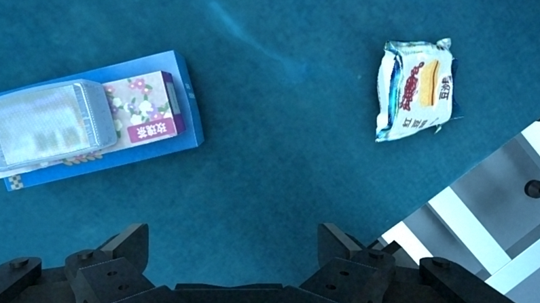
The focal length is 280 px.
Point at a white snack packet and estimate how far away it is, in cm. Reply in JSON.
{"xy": [424, 75], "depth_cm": 28.7}
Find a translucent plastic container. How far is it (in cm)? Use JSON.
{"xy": [58, 117], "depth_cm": 21.0}
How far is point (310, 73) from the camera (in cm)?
32.5
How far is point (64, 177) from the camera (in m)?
0.290
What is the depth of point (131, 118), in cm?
24.4
